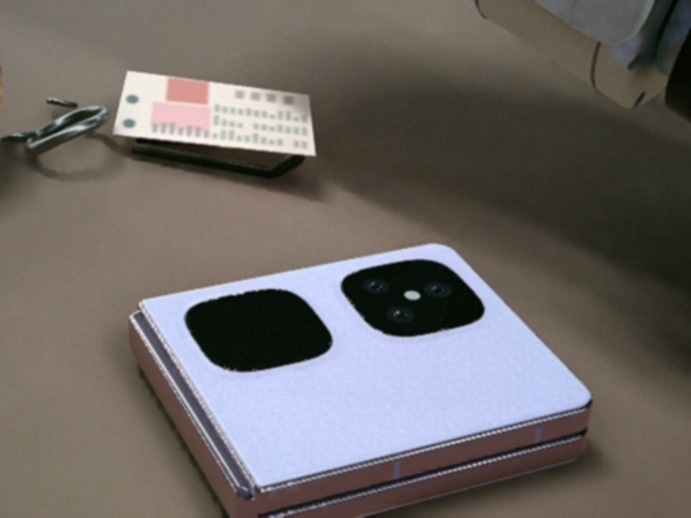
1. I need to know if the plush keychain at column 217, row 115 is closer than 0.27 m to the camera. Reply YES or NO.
NO
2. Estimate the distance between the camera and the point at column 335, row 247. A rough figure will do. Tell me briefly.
Its depth is about 0.44 m.
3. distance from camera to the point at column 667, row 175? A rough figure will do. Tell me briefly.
0.49 m or so.
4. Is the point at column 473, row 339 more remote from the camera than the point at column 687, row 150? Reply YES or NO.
NO
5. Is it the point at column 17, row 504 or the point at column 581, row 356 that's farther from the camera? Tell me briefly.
The point at column 581, row 356 lies farther out.
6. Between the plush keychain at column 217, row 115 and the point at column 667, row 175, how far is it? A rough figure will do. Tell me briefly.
About 0.14 m apart.
